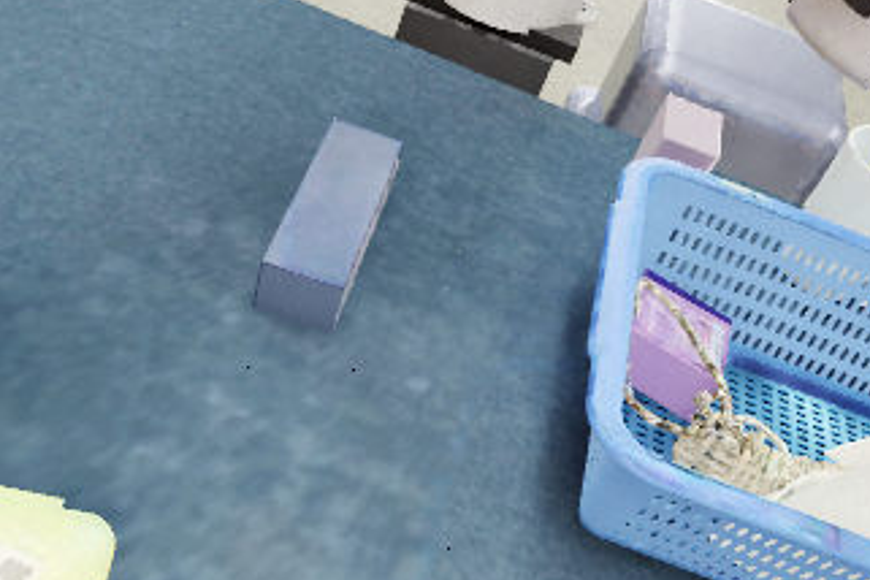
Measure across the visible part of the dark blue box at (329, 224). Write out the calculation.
Actual span ≈ 5.2 cm
Opposite edges: (289, 208), (368, 240)
Apparent span = √((368 − 289)² + (240 − 208)²) = 85 px
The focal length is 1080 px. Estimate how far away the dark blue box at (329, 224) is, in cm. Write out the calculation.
Depth = focal length × actual span ÷ apparent span = 1080 × 5.2 ÷ 85 = 66.1 cm
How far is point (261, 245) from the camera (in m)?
0.69
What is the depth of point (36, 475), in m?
0.53
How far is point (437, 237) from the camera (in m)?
0.74
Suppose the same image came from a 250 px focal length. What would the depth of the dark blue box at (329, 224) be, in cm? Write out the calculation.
Depth = focal length × actual span ÷ apparent span = 250 × 5.2 ÷ 85 = 15.3 cm
